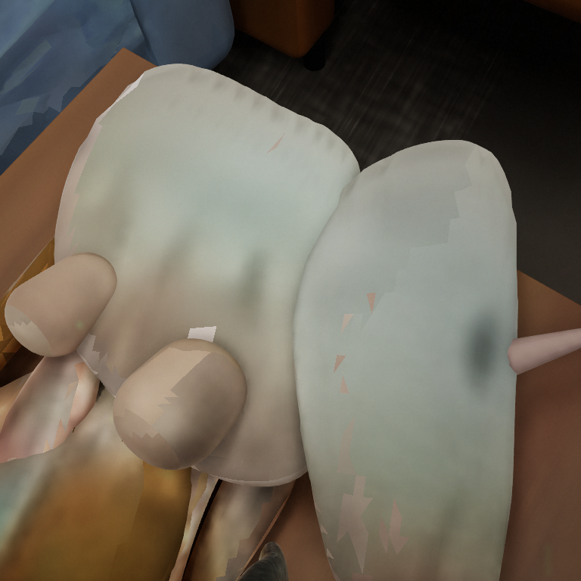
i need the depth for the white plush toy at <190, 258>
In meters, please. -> 0.195 meters
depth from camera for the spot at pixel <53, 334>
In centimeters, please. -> 17.6 centimeters
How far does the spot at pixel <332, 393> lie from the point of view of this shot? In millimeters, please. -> 167 millimeters
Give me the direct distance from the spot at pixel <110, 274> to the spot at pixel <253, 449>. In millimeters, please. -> 87 millimeters
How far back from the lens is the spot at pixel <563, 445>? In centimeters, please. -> 20.2 centimeters
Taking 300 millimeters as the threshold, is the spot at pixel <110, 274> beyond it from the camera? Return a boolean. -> False
